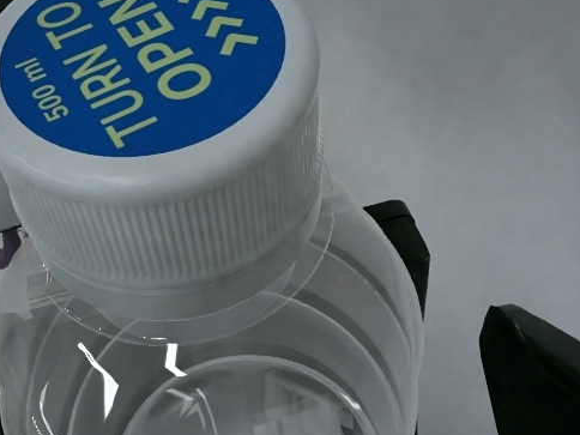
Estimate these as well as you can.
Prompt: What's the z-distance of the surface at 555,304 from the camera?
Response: 441 mm

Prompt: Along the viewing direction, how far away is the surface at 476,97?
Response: 529 mm

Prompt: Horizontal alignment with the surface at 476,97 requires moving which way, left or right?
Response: right

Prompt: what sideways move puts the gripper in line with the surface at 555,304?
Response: 172 mm to the right

